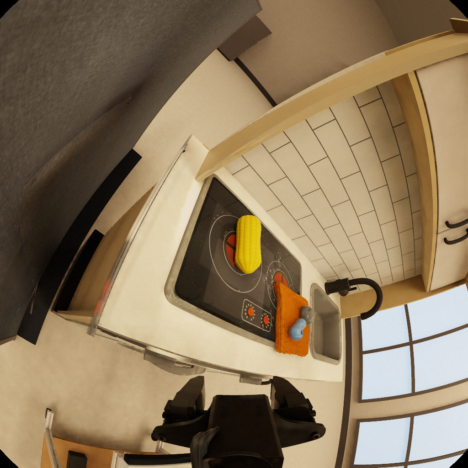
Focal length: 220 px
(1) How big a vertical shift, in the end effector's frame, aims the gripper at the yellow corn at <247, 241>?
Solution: Aligning the fingers with the yellow corn at <247, 241>, as seen in the wrist camera, takes a vertical move of 13 centimetres up.
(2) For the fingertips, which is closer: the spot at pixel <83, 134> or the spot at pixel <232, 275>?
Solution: Comparing distances from the fingertips to the spot at pixel <83, 134> and to the spot at pixel <232, 275>, the shorter one belongs to the spot at pixel <232, 275>.
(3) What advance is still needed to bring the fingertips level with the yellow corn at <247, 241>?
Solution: The axial distance from the jaws to the yellow corn at <247, 241> is 10 centimetres.
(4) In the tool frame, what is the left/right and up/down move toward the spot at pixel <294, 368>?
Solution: The sideways and vertical offset from the gripper's axis to the spot at pixel <294, 368> is 10 centimetres right and 8 centimetres down.
